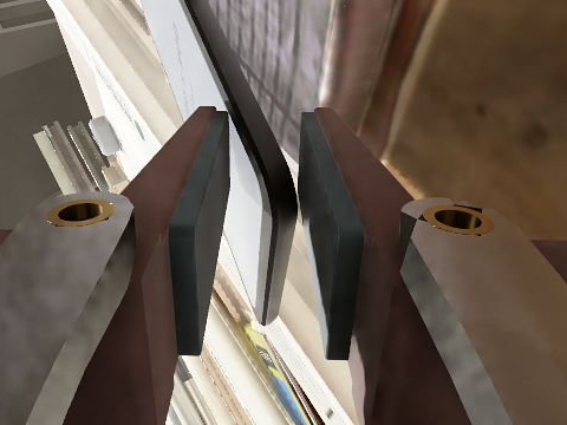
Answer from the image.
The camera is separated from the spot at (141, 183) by 6 cm.
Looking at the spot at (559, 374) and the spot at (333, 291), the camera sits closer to the spot at (559, 374).
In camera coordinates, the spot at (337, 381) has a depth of 20 cm.
